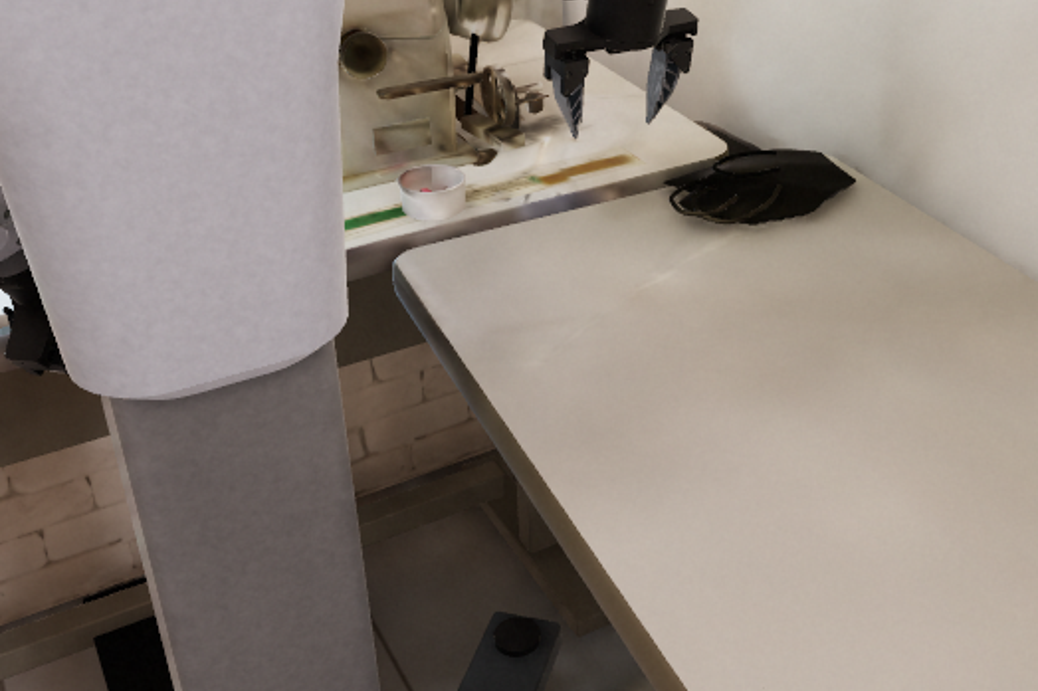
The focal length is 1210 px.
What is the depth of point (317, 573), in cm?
73.8
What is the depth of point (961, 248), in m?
1.098
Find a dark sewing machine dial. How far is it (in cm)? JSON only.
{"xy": [359, 54], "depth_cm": 112.9}
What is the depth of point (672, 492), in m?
0.800
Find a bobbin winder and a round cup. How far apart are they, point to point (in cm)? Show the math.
Bobbin winder: pixel (498, 111), depth ≈ 126.7 cm
Round cup: pixel (440, 195), depth ≈ 109.6 cm
Difference in the image plane ≈ 10.3 cm
Depth difference = 126.7 - 109.6 = 17.1 cm
Straight-line distance = √(difference in the image plane² + depth difference²) = √(10.3² + 17.1²) = 20.0 cm
